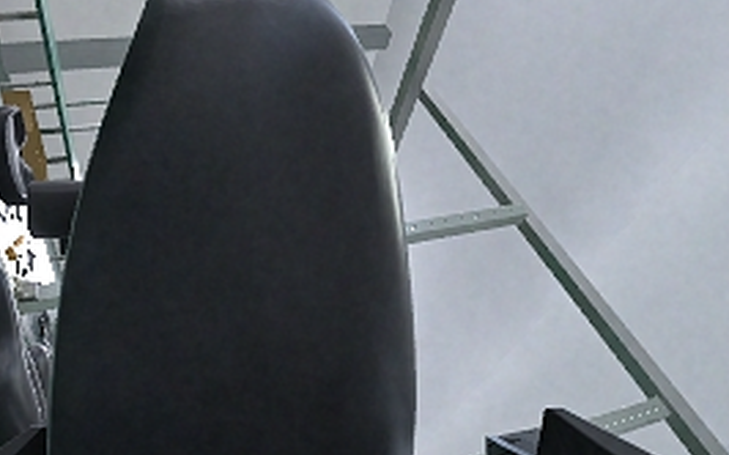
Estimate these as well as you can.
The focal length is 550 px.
**quick q: the upright seat located at (242, 330) under 40 mm from the cam?
A) No
B) Yes**
A)

**How far does the spot at (250, 138) lie from the point of view of this shot?
A) 68 mm
B) 220 mm
C) 149 mm
D) 101 mm**
A)

**what is distance of the spot at (245, 291) to the camera
A) 62 mm
B) 33 mm**
A)

**Which is farther out, the spot at (319, 338) or the spot at (53, 185)?
A) the spot at (319, 338)
B) the spot at (53, 185)**
B)

**what depth is the spot at (343, 420) at
A) 273 mm
B) 67 mm
C) 135 mm**
B)

**How far away from the viewer does the spot at (184, 174) sit?
A) 40 mm
B) 64 mm**
B)

